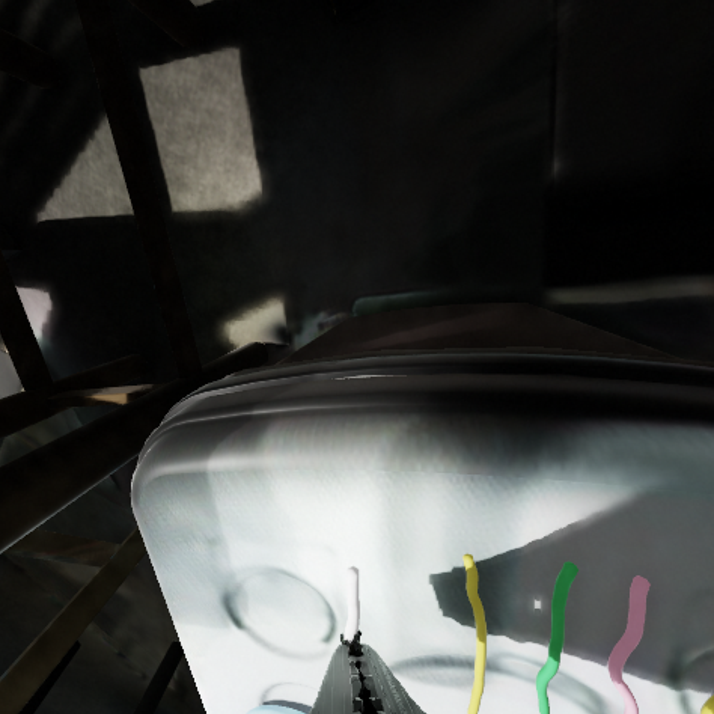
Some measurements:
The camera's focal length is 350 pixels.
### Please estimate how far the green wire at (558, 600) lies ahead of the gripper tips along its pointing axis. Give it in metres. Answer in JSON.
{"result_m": 0.006}

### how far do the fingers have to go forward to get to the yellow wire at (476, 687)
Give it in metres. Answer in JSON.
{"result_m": 0.025}

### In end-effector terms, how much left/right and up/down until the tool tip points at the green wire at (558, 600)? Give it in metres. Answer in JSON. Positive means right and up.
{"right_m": 0.058, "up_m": 0.013}

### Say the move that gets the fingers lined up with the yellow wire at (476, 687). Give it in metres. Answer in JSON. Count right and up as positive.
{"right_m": 0.043, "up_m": -0.028}

